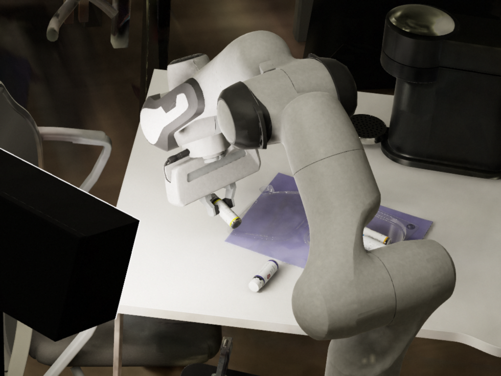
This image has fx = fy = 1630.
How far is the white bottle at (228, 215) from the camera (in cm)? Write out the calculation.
True size ≈ 6.6 cm
Opposite edges: (213, 200), (238, 226)
Size in the image = √((238 - 213)² + (226 - 200)²) = 36 px
Distance = focal length × true size / size in the image = 1630 × 6.6 / 36 = 298.8 cm
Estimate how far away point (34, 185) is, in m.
2.52
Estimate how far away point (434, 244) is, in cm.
235.7
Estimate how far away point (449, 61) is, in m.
3.16
